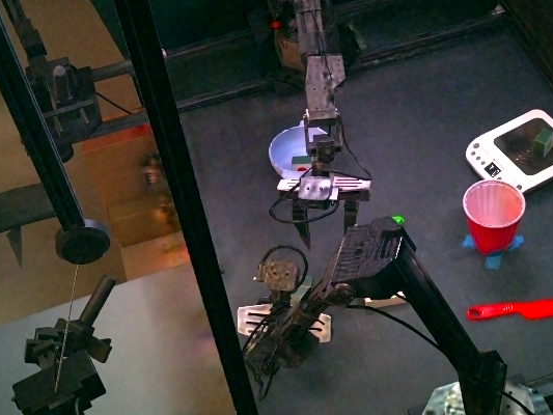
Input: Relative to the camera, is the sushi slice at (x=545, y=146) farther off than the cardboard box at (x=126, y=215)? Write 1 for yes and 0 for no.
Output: 0
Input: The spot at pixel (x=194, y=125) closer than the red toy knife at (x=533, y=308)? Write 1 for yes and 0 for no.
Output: 0
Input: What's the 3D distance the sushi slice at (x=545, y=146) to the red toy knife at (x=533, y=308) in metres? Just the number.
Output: 0.32
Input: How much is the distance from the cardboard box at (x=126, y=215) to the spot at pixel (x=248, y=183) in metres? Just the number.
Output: 0.49
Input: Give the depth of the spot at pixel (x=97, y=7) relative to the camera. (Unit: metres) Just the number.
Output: 2.04
